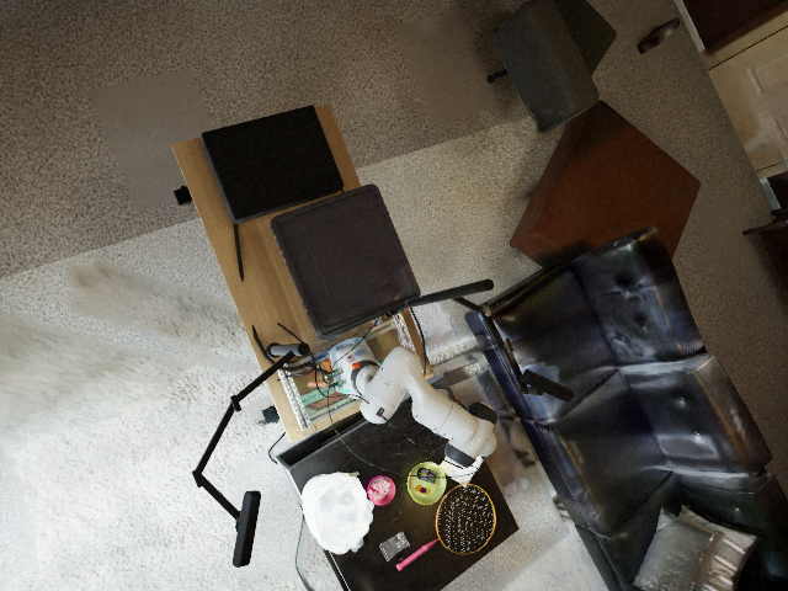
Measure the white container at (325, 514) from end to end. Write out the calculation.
True span ~ 26.5 cm
Opposite edges: (328, 474), (350, 547)
Apparent span = sqrt((350 - 328)**2 + (547 - 474)**2) = 76 px
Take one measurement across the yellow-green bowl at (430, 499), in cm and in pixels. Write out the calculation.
True span ~ 16.2 cm
Opposite edges: (408, 490), (444, 490)
Apparent span = 444 - 408 = 36 px
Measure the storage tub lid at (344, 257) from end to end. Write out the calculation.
True span ~ 44.8 cm
Opposite edges: (321, 200), (370, 320)
Apparent span = sqrt((370 - 321)**2 + (320 - 200)**2) = 130 px
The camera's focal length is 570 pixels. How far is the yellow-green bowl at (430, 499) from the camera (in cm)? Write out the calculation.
Distance from the camera = focal length * true span / apparent span = 570 * 16.2 / 36 = 256.5 cm
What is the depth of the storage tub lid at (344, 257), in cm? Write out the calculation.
Distance from the camera = focal length * true span / apparent span = 570 * 44.8 / 130 = 196.4 cm
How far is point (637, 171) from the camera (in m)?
3.20
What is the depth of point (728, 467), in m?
2.82
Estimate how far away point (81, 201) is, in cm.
253.2
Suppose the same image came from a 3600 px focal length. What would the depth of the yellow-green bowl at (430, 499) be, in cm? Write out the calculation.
Distance from the camera = focal length * true span / apparent span = 3600 * 16.2 / 36 = 1620.0 cm
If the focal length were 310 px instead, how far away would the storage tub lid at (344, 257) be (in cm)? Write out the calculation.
Distance from the camera = focal length * true span / apparent span = 310 * 44.8 / 130 = 106.8 cm
